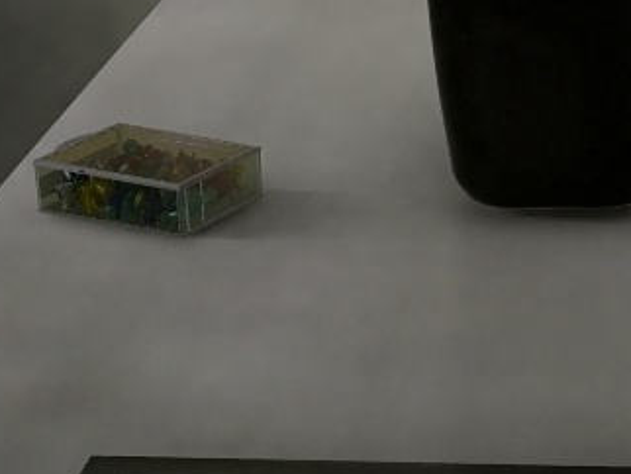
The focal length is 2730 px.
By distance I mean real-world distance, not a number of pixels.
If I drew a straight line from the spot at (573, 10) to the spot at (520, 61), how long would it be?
0.04m

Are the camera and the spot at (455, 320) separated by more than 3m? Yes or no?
no

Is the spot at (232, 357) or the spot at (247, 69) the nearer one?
the spot at (232, 357)

